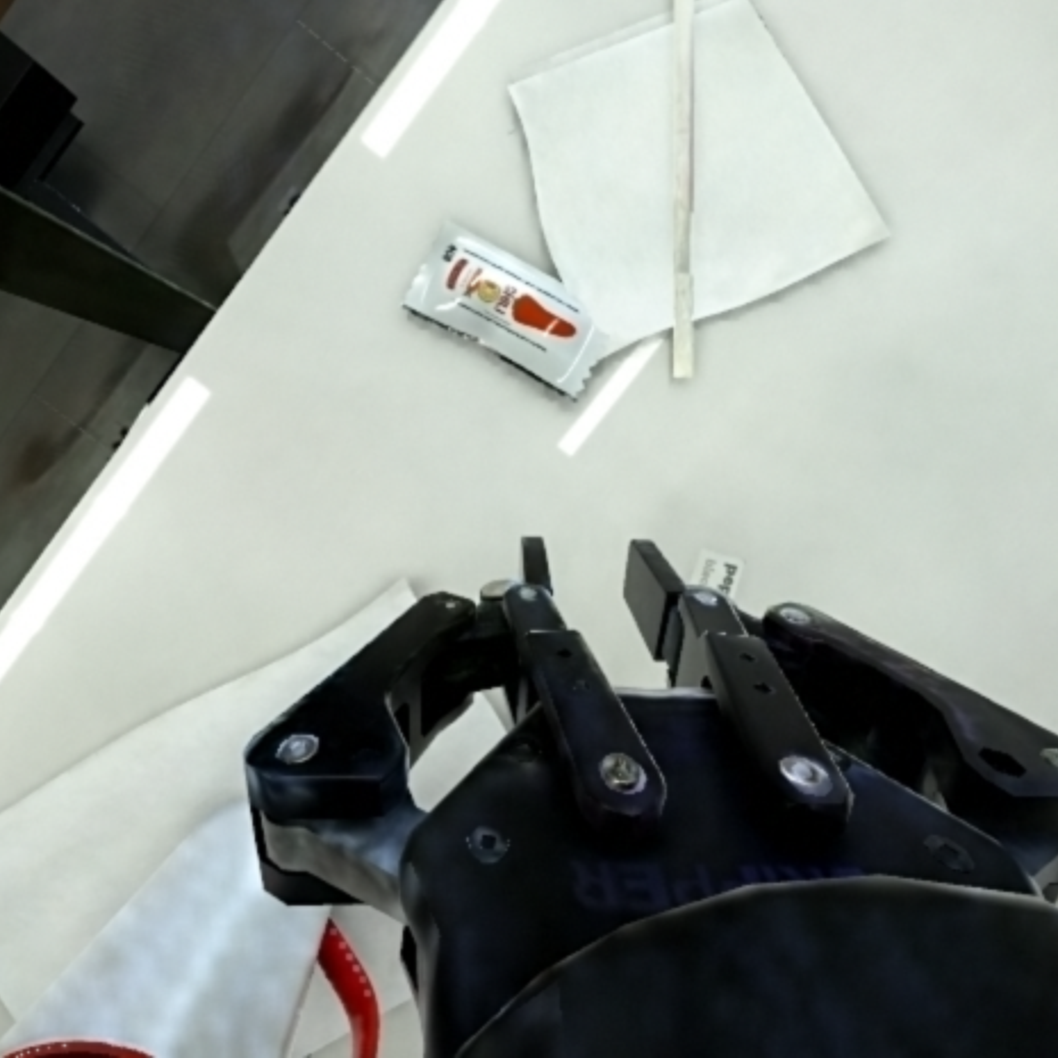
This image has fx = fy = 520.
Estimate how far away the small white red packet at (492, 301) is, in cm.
22.9
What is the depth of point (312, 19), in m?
1.01
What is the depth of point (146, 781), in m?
0.25
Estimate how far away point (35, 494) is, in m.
1.09
